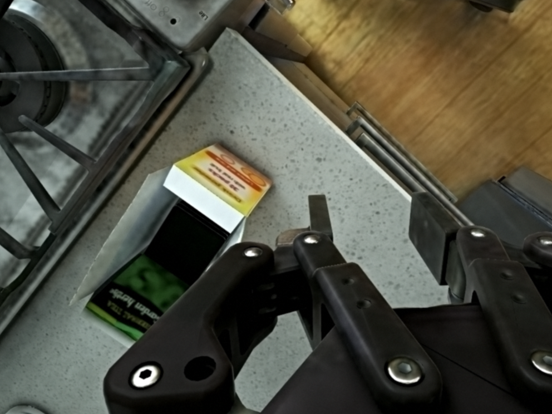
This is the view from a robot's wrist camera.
Operator: Estimate depth: the tea package at (x=106, y=309). A rough figure will do. Spell it out.
Robot: thirty-three centimetres
Operator: What's the length of the vector from the spot at (x=526, y=137) to the tea package at (x=106, y=309)? A rough figure will do. Spell it out.
Robot: one hundred twenty-six centimetres
Operator: How far is the spot at (x=151, y=203) from the spot at (x=14, y=36)? A rough figure will do. Spell it out.
Robot: twenty-two centimetres
Operator: I'm trying to tell which is farther from the camera, the spot at (x=14, y=36) or the spot at (x=1, y=343).
Robot: the spot at (x=1, y=343)
Operator: Give me the depth of the spot at (x=526, y=137). A rough figure will do. Spell it out.
Robot: one hundred sixteen centimetres
Operator: Compared to the spot at (x=409, y=310), how much farther from the lens is the spot at (x=55, y=28)? A rough figure will do. Spell it out.
Robot: thirty-one centimetres
